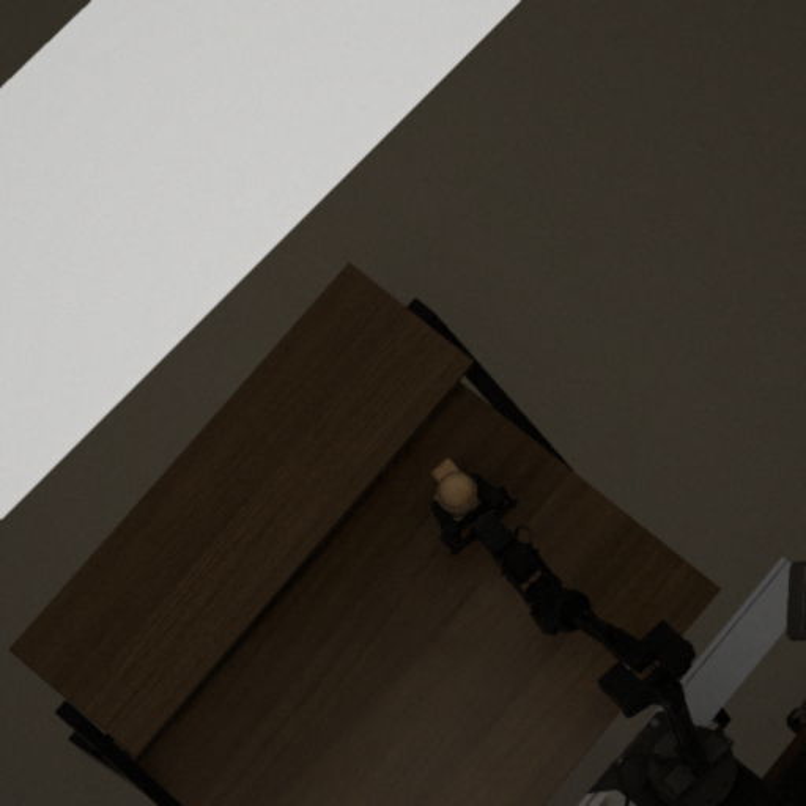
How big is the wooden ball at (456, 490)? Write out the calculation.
Physical span ≈ 4.1 cm
Edge pixels: (456, 474), (456, 508)
Apparent span = 508 - 474 = 34 px
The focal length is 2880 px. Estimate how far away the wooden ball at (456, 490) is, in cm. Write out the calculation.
Distance = focal length * physical span / apparent span = 2880 * 4.1 / 34 = 347.3 cm
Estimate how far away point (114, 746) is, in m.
3.457
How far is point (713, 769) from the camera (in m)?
3.439
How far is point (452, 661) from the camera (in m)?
3.564
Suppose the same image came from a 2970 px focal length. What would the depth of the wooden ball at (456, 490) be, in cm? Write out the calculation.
Distance = focal length * physical span / apparent span = 2970 * 4.1 / 34 = 358.1 cm
